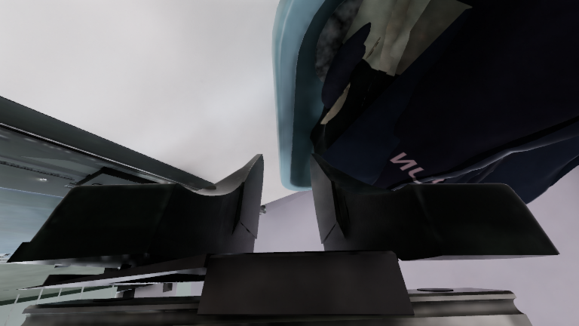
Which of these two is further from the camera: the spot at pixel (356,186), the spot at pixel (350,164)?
The spot at pixel (350,164).
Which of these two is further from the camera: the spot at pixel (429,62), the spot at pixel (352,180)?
The spot at pixel (429,62).
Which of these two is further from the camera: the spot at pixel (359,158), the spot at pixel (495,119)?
The spot at pixel (359,158).
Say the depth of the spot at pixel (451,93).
9.6 centimeters.
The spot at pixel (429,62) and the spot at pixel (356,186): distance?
9.5 centimeters.
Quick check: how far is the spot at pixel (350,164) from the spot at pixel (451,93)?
9.0 centimeters.
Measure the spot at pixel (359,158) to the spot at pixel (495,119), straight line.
8.5 centimeters.
